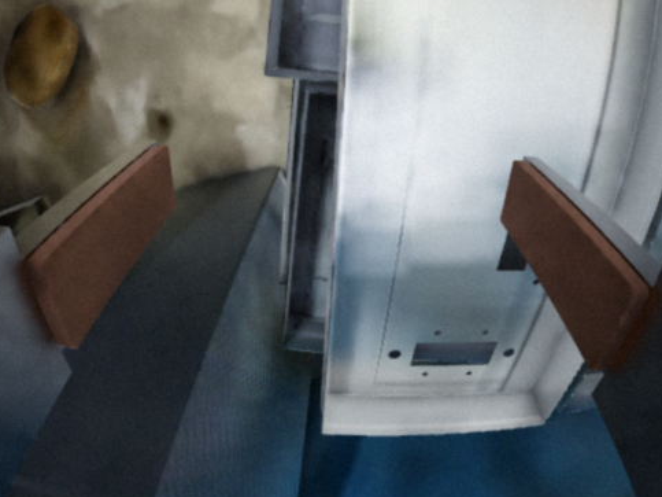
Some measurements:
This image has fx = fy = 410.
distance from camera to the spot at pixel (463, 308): 19.4 cm
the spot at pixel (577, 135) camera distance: 14.5 cm
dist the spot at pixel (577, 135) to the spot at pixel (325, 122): 11.1 cm
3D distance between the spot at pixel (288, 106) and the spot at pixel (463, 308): 23.7 cm
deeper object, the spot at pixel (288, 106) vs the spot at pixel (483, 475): The spot at pixel (288, 106)
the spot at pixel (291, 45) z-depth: 15.8 cm
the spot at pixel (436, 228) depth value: 17.0 cm
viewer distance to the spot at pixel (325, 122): 17.6 cm
